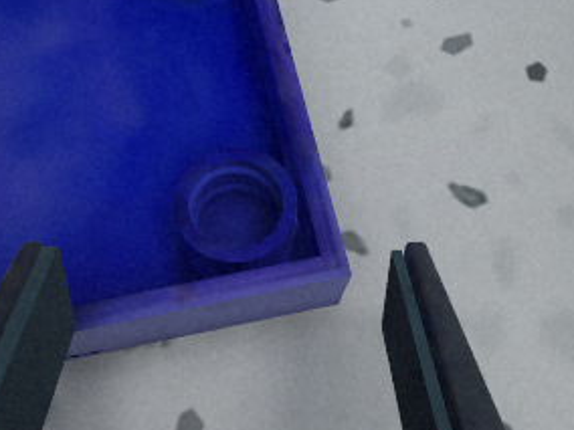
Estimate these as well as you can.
Question: Let me know the depth of the spot at pixel (x=114, y=140). Use centimetres.
Answer: ~20.7 centimeters

Question: In this image, is the spot at pixel (x=540, y=283) over 10 centimeters away from the camera?
Answer: Yes

Question: How far from the camera would you say the spot at pixel (x=219, y=61) is, in centimetres?
Answer: ~21.8 centimeters

Question: Is the camera more than 50 centimeters away from the spot at pixel (x=340, y=87)?
Answer: No

Question: Please tell me the depth of the spot at pixel (x=51, y=11) as seen from the camera. Use centimetres.
Answer: ~22.4 centimeters

Question: Where along the depth axis is the spot at pixel (x=467, y=114), counting from the camera, in centimetres?
Answer: ~22.2 centimeters

